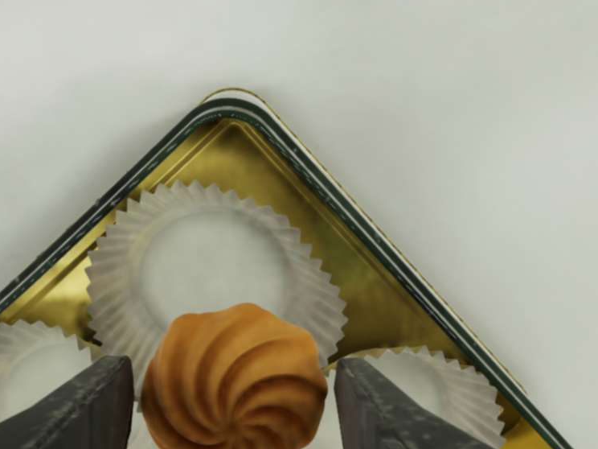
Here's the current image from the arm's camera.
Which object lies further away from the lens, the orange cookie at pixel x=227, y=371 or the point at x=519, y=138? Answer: point at x=519, y=138
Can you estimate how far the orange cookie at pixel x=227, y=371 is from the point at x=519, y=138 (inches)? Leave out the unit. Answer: 5.5
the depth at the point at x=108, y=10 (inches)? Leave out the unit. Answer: 8.1
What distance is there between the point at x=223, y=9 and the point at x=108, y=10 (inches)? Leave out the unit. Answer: 1.4
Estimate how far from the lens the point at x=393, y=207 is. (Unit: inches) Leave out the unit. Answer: 9.1
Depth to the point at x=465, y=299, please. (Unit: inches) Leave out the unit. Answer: 9.5
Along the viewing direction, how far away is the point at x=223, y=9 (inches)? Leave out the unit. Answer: 8.2
